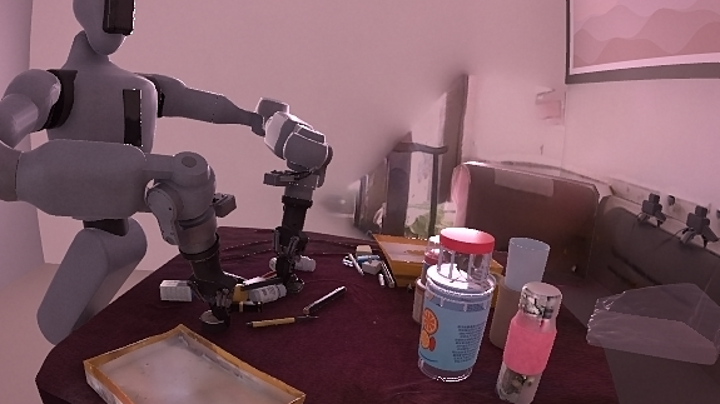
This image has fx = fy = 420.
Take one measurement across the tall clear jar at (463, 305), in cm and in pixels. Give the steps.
Physical size ≈ 10.1 cm
Endpoints: (424, 296), (488, 312)
Apparent size = √((488 − 424)² + (312 − 296)²) = 66 px
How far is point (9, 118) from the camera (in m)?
0.54
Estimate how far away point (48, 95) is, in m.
0.65
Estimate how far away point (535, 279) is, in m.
0.67
